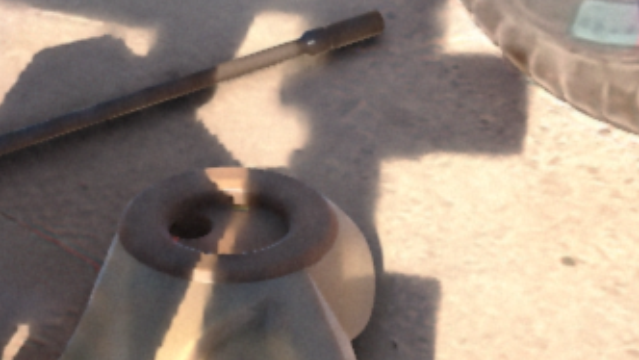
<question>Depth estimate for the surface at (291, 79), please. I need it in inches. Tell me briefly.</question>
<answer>Estimated at 28.8 inches.</answer>
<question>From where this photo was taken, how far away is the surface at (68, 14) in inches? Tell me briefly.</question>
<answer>30.0 inches from the camera.</answer>
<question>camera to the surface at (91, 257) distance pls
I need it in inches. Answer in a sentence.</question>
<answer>It's 24.5 inches away.</answer>
